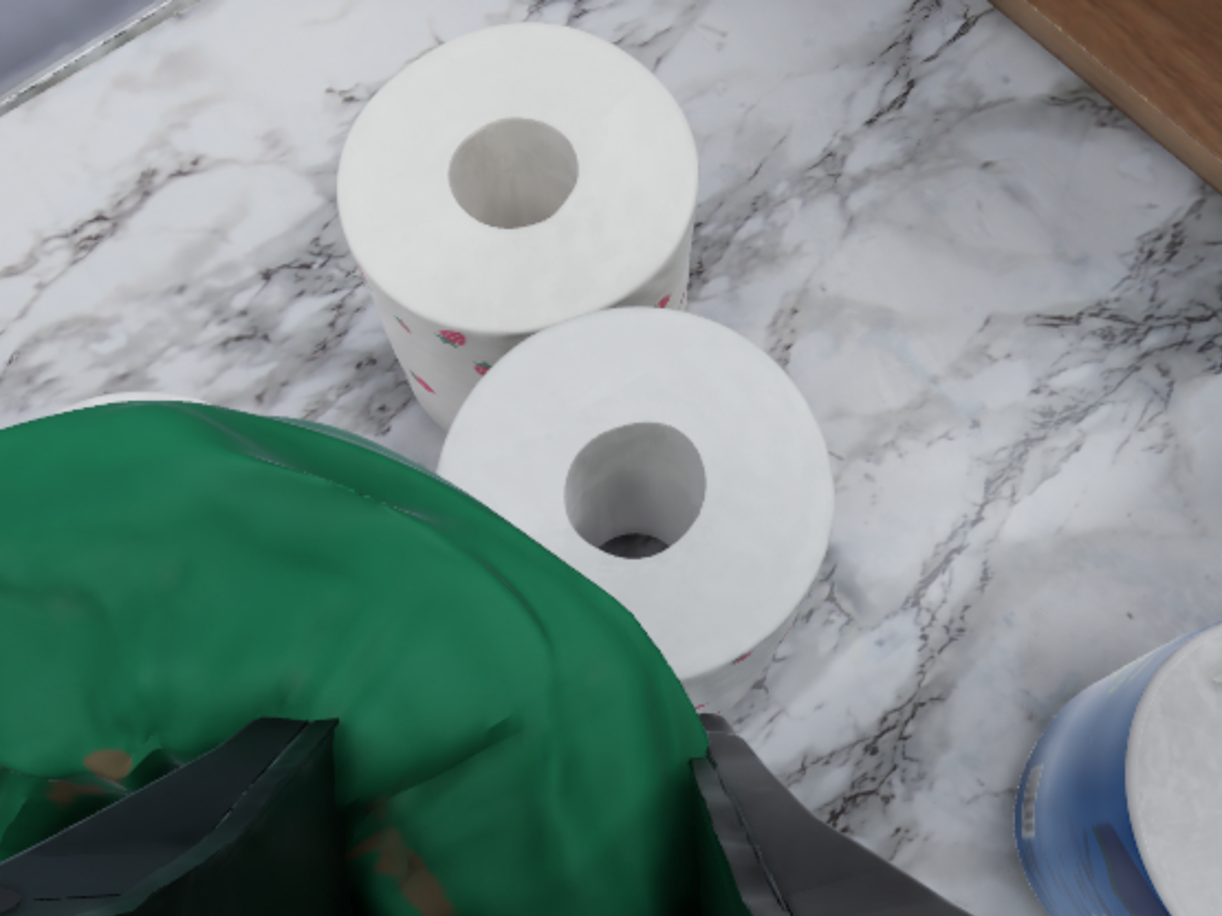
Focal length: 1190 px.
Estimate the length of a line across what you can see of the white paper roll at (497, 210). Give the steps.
Physical size ≈ 11.2 cm
Opposite edges: (363, 278), (684, 116)
Size in the image = √((684 - 363)² + (278 - 116)²) = 360 px
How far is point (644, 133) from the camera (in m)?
0.37
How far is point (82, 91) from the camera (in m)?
0.53
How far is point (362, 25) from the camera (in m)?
0.53
